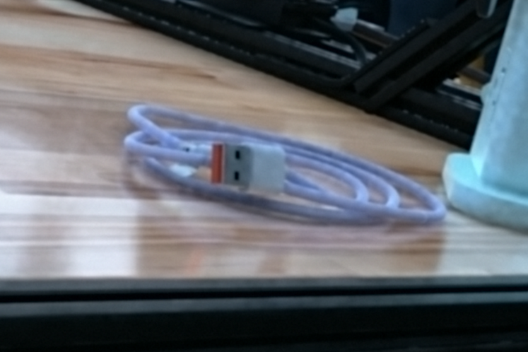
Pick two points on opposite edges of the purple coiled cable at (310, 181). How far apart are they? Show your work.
Physical size ≈ 11.1 cm
Edge pixels: (125, 138), (446, 213)
Apparent size = sqrt((446 - 125)^2 + (213 - 138)^2) = 330 px
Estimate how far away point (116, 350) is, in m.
0.299
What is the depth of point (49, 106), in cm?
50.1
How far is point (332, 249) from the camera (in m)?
0.387
